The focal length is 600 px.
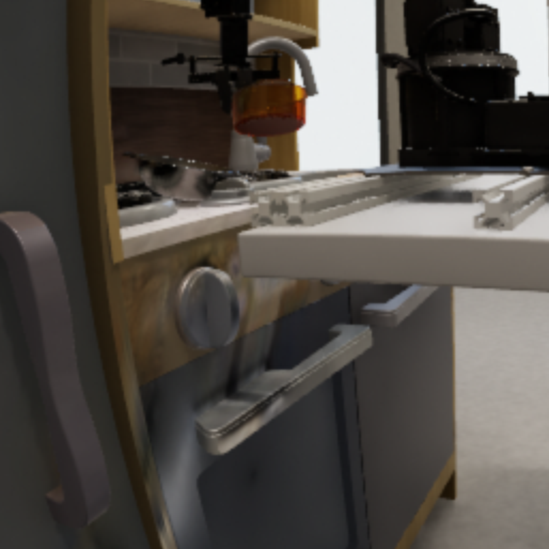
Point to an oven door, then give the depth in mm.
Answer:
(238, 532), 479 mm

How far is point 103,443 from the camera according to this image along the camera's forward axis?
360mm

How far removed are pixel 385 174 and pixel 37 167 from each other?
0.226 meters

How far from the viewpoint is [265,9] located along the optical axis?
1.017 metres

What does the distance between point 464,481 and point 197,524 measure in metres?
0.818

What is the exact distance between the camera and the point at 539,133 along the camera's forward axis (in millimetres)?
367

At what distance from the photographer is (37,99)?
0.311m

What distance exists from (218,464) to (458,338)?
1.578 m

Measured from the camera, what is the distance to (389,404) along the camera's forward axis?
0.730 metres

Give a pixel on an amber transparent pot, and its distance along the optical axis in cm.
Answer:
(283, 107), 61.6 cm

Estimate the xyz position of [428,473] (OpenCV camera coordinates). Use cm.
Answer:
(23.1, 30.9, 87.8)

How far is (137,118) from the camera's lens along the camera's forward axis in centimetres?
86.7

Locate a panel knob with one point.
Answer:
(218, 321)

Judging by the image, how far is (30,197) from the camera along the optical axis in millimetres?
314

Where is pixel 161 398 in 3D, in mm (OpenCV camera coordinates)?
(-76, 79, 389)

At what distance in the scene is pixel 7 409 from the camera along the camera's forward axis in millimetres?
302
